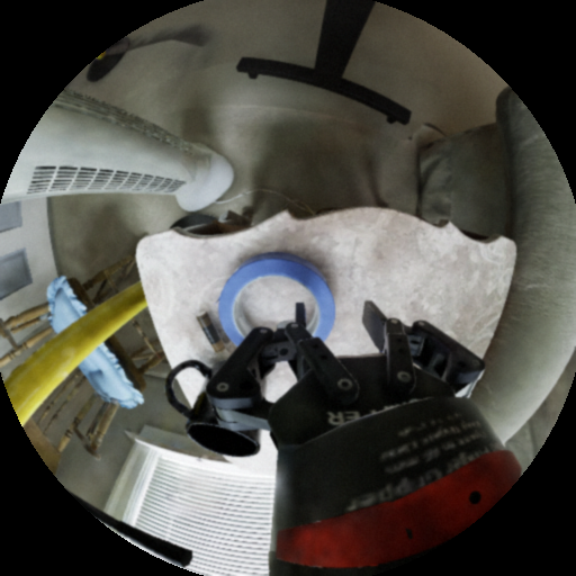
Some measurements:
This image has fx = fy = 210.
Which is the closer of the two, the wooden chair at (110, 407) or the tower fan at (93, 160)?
the tower fan
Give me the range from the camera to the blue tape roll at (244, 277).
6.8 inches
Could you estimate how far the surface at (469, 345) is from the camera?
9.2 inches
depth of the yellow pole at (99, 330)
9.8 inches
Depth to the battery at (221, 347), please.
8.5 inches
